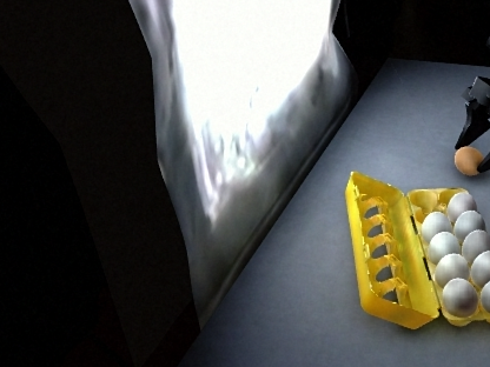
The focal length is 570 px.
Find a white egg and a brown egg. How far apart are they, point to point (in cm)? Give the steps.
White egg: pixel (465, 298), depth ≈ 65.9 cm
Brown egg: pixel (474, 157), depth ≈ 92.7 cm
Gap in the image plane ≈ 20.5 cm
Depth gap = 92.7 - 65.9 = 26.8 cm
Total distance = sqrt(gap in the image plane^2 + depth gap^2) = sqrt(20.5^2 + 26.8^2) = 33.7 cm
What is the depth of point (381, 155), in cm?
102.5
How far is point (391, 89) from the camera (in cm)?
124.3
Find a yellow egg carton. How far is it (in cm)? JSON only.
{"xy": [410, 249], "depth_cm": 78.6}
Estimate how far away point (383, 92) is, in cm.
123.7
